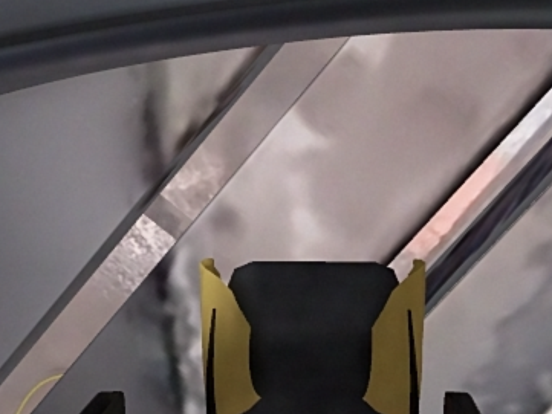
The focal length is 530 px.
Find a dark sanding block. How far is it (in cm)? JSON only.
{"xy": [280, 344], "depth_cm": 14.5}
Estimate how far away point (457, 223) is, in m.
0.57
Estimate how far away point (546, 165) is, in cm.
16.5
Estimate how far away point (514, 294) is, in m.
0.16
